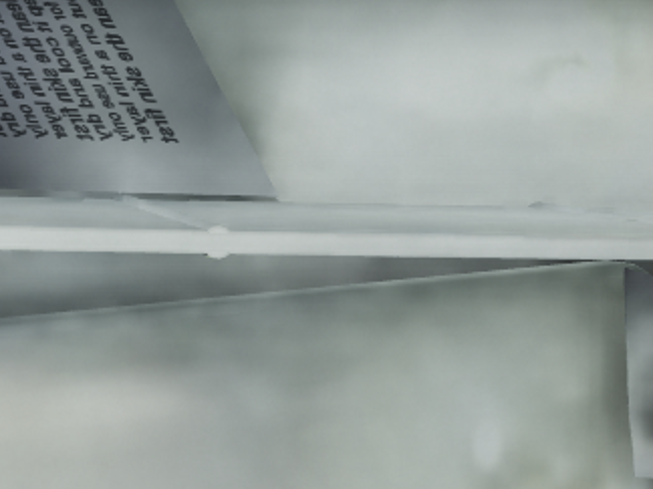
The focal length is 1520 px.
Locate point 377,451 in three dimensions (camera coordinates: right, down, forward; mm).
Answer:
(6, 23, 169)

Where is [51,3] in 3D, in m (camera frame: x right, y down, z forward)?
(-0.029, -0.026, 0.162)

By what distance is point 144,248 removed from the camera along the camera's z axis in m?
0.117

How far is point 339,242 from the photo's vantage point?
0.122m

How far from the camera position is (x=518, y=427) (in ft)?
0.569

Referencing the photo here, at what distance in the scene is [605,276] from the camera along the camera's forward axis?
177mm

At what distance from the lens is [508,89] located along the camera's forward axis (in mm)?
180

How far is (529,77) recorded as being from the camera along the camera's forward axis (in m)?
0.180

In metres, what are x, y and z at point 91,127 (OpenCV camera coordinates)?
(-0.025, -0.013, 0.163)

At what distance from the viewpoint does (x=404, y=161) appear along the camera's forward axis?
0.580ft

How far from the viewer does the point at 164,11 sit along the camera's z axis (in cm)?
16.6

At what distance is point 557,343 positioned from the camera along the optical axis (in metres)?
0.175
